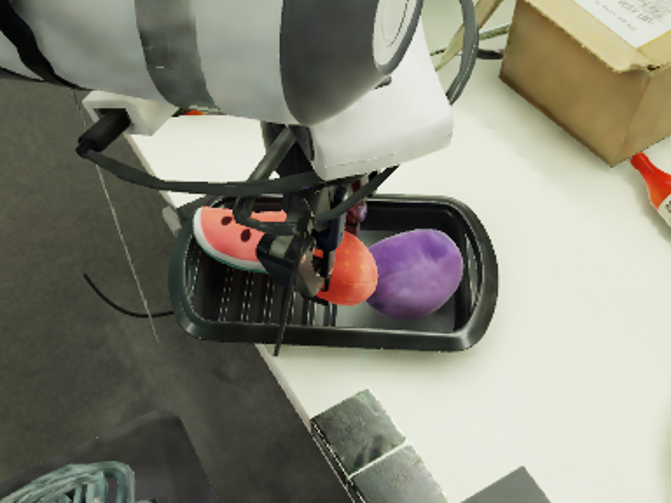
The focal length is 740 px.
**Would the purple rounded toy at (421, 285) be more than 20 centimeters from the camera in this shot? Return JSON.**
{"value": true}

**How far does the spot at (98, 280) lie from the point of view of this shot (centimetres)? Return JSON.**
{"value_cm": 156.3}

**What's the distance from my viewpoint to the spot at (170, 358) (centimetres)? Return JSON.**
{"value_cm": 144.3}

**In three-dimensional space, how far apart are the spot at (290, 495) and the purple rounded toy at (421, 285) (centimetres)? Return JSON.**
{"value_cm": 85.3}

